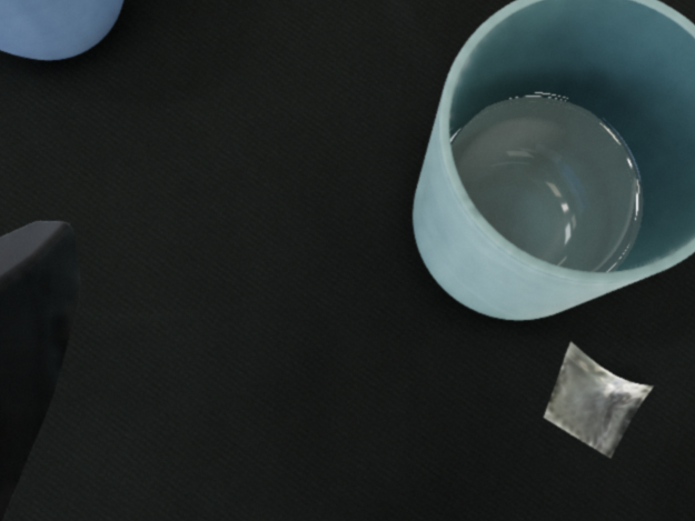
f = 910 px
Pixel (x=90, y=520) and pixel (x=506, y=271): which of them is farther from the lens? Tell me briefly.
That would be pixel (x=90, y=520).
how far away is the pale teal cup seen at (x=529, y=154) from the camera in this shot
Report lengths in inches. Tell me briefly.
Its depth is about 11 inches.
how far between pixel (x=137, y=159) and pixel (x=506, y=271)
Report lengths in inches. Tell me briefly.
approx 6 inches
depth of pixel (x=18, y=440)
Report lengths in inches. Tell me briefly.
4 inches, roughly.
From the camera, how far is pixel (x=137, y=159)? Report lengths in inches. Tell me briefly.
Pixel (x=137, y=159) sits about 12 inches away.
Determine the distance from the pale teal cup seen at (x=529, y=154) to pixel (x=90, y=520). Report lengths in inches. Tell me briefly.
approx 7 inches
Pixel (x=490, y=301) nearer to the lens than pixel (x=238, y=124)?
yes
